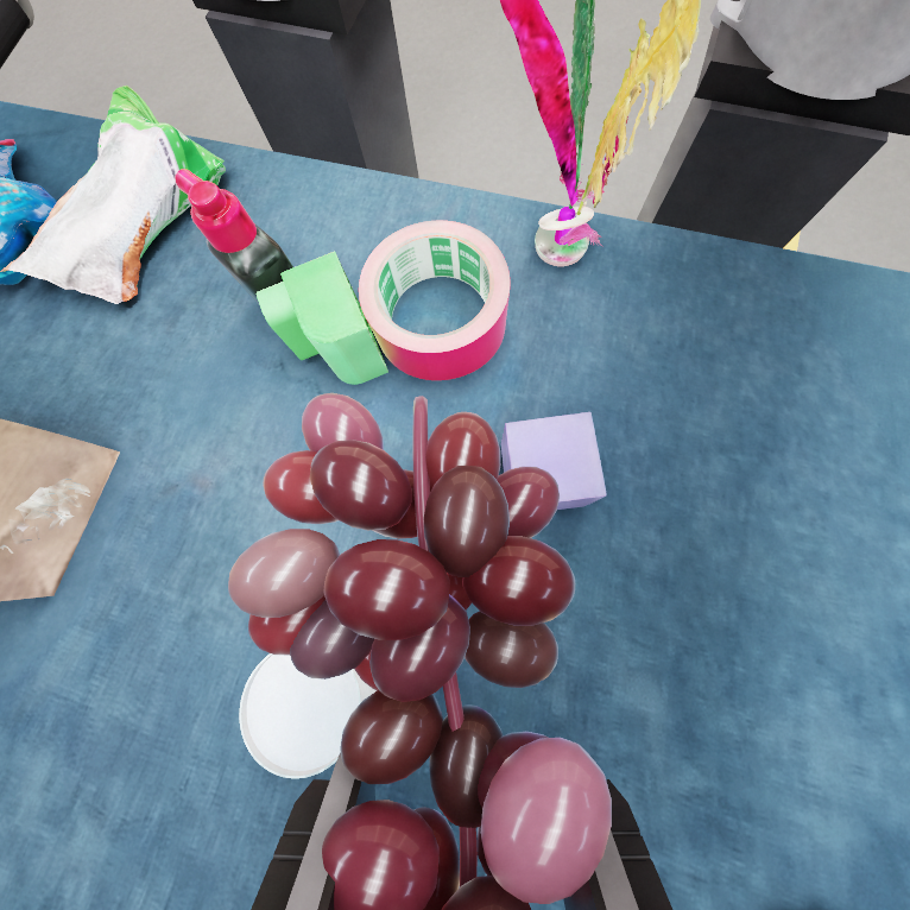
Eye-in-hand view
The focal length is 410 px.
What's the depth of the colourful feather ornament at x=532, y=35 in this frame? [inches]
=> 7.3 inches.
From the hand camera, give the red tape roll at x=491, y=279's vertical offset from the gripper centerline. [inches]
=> Up 6.2 inches.
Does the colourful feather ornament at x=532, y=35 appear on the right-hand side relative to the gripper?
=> Yes.
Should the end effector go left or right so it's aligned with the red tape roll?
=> Right.
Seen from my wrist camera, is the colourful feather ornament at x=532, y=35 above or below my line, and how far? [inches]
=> Up 9.7 inches.
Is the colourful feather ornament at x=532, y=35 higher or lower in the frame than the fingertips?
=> Higher.
